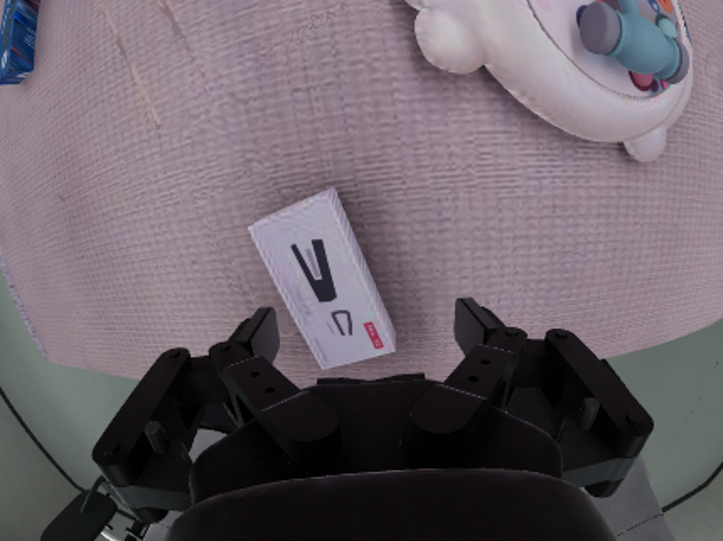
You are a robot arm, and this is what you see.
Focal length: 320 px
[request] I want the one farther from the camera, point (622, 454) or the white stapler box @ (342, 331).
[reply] the white stapler box @ (342, 331)
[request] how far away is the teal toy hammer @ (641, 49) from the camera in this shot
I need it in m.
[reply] 0.090 meters
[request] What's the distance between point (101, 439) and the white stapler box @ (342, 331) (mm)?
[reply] 187 millimeters
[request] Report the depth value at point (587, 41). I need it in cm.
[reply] 10.9 centimeters
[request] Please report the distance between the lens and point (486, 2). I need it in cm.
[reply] 12.6 centimeters
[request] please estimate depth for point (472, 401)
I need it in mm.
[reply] 61 millimeters
